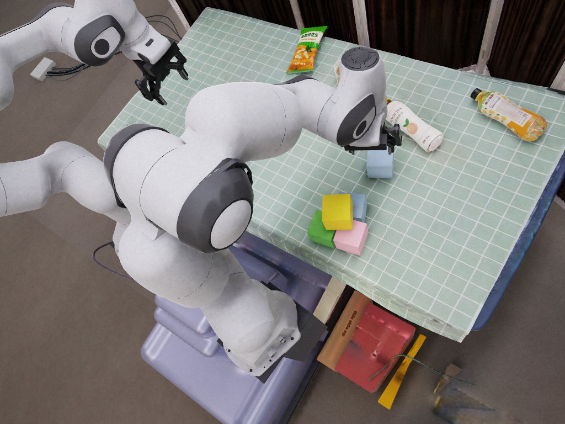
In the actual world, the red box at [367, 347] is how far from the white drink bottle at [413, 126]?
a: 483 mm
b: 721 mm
b
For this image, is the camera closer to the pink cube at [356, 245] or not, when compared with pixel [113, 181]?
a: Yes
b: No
b
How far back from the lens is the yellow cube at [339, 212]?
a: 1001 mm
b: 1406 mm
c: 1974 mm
a
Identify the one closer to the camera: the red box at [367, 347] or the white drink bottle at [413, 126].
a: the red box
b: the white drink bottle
b
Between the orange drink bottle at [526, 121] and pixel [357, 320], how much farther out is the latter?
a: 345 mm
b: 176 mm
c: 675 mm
a
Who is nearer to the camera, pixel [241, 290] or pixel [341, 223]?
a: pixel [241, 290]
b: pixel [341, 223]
a
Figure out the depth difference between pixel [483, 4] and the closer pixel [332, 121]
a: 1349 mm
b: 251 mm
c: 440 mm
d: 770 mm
d
